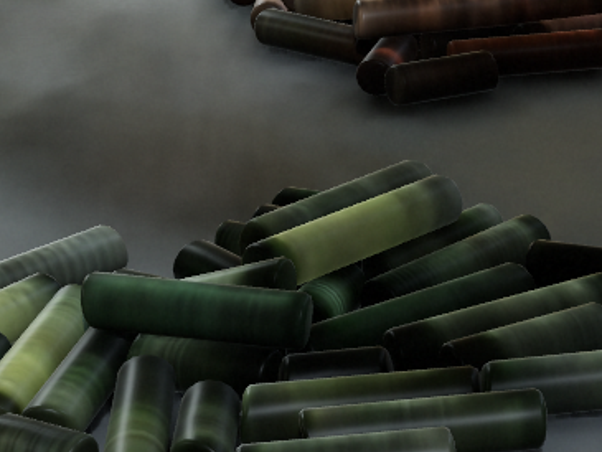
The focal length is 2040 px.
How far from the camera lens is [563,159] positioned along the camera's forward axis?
37.2cm

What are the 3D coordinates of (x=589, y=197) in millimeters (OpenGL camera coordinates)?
(50, 5, -353)

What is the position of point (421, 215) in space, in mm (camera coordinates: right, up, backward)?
(19, 2, -315)

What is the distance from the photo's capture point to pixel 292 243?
0.301 m

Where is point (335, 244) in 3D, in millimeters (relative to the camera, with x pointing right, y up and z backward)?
(5, -3, -305)

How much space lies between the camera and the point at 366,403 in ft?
0.876

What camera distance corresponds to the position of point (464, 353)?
0.280 meters

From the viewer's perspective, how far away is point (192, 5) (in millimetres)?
485

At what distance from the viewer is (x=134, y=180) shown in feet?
1.235

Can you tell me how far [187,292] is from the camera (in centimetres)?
28.7

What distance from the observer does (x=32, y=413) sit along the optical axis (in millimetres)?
273

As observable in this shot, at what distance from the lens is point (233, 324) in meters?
0.284
